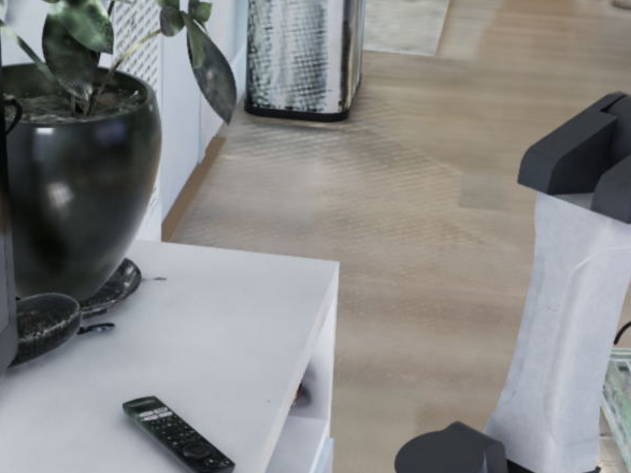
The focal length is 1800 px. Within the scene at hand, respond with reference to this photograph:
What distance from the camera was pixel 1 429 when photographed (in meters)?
1.703

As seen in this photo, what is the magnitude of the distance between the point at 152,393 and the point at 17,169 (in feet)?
0.877

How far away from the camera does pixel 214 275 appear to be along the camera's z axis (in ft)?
6.764

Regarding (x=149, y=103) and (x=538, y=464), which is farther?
(x=149, y=103)

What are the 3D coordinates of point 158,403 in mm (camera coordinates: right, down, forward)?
(-151, 161, 1733)

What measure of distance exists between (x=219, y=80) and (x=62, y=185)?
210 millimetres

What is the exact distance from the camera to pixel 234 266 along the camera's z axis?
209.1 cm

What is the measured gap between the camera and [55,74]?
1781 millimetres

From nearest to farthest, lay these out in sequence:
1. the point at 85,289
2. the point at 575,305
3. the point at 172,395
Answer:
the point at 575,305
the point at 172,395
the point at 85,289

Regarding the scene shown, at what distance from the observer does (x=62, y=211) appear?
6.073ft

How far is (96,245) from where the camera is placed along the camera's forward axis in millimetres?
1896

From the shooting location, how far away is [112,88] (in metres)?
2.006

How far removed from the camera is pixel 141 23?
2668mm

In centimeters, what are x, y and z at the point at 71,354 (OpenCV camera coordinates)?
(-25.2, 12.2, 185.8)

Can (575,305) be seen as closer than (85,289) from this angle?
Yes

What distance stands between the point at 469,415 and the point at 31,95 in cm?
129.0

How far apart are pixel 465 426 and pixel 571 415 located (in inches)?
2.91
